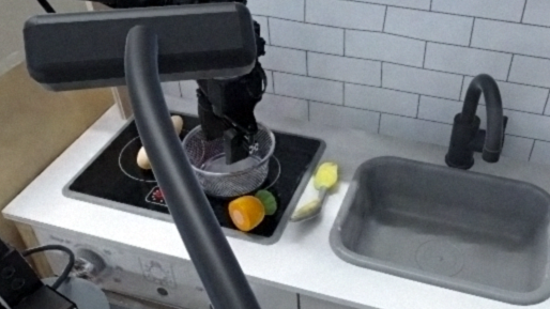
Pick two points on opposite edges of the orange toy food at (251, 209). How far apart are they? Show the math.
Actual span: about 5.3 cm
Endpoints: (232, 219), (274, 198)
Apparent span = sqrt((274 - 232)^2 + (219 - 198)^2) = 47 px
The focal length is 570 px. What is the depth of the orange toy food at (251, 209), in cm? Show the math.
Distance = focal length * actual span / apparent span = 570 * 5.3 / 47 = 64.3 cm
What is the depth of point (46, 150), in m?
0.714
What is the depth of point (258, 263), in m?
0.602
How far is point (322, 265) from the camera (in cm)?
60.0
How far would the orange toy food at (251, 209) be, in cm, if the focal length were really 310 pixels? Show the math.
Distance = focal length * actual span / apparent span = 310 * 5.3 / 47 = 35.0 cm
